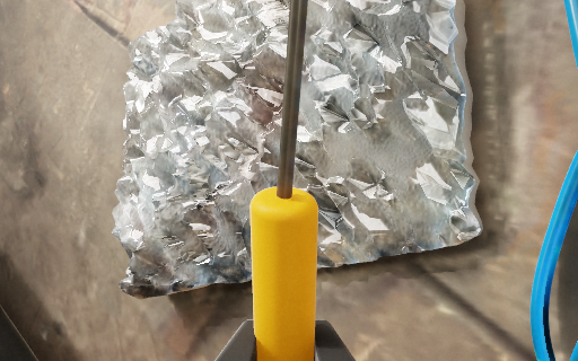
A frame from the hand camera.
Camera-to-blue hose at 561,209 range? 0.301 m
How far is the point at 220,155 away from the yellow handled awl at 294,310? 0.311 m
What distance is the yellow handled awl at 294,310 from the camera at? 0.096 m
Who's farther from the camera here, the point at 204,169 or the point at 349,168? the point at 204,169
Estimate the distance from the camera to the point at 375,256. 0.359 m
How far back from the lens is the point at 408,150? 0.336 m
How far back from the lens is the point at 243,111? 0.385 m
Which lies at a shorter distance from the camera: the point at 453,76 or the point at 220,155? the point at 453,76
